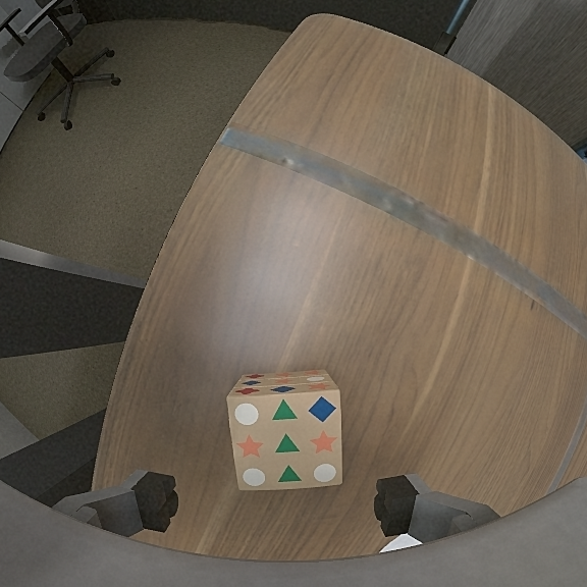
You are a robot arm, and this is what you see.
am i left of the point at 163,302 no
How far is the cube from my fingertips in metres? 0.046 m
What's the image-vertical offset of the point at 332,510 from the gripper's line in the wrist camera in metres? 0.086 m down
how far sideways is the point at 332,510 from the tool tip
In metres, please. 0.040 m right
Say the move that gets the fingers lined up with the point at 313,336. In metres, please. 0.022 m right, then 0.055 m up
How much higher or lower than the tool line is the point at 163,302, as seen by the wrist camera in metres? 0.077 m up
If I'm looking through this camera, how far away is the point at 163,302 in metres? 0.193 m
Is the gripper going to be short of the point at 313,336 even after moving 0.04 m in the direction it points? yes
